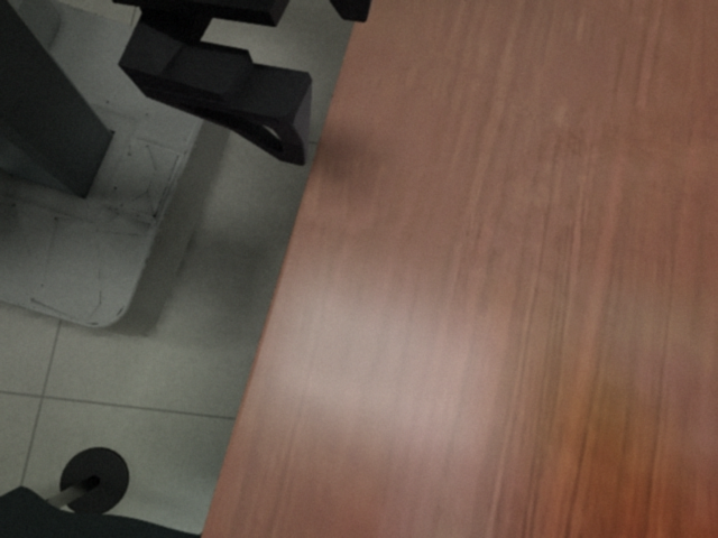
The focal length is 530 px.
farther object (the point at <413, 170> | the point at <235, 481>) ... the point at <413, 170>
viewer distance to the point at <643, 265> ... 38.6 centimeters
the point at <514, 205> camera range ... 38.3 centimeters
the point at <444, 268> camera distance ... 36.7 centimeters
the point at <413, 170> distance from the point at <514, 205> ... 7.8 centimeters
